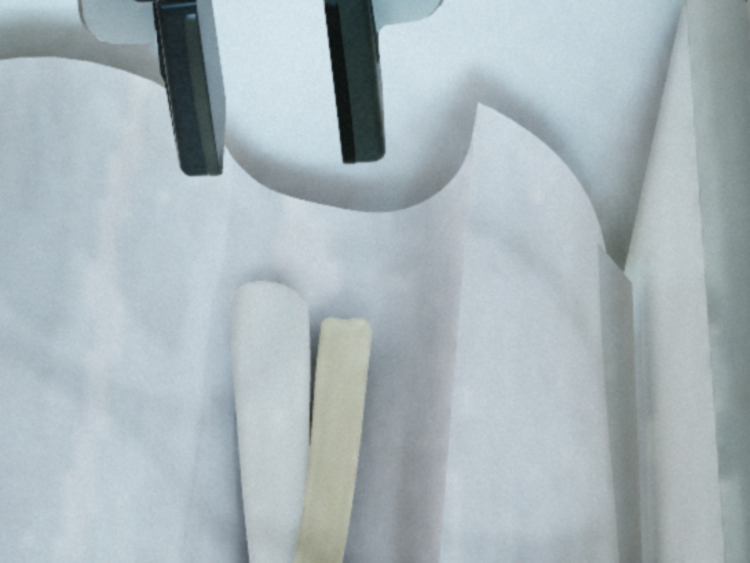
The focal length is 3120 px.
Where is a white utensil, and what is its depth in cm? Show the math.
Location: (273, 390)
Endpoints: (237, 421), (309, 421)
Apparent size = 309 - 237 = 72 px
Physical size ~ 1.5 cm
Distance from the camera = focal length * physical size / apparent size = 3120 * 1.5 / 72 = 65.0 cm
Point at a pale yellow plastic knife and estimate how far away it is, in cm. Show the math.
Location: (343, 346)
Endpoints: (311, 438), (360, 444)
Apparent size = sqrt((360 - 311)**2 + (444 - 438)**2) = 49 px
Physical size ~ 1.0 cm
Distance from the camera = focal length * physical size / apparent size = 3120 * 1.0 / 49 = 63.7 cm
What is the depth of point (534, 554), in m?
0.597
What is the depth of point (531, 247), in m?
0.663
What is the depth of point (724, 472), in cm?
57.5
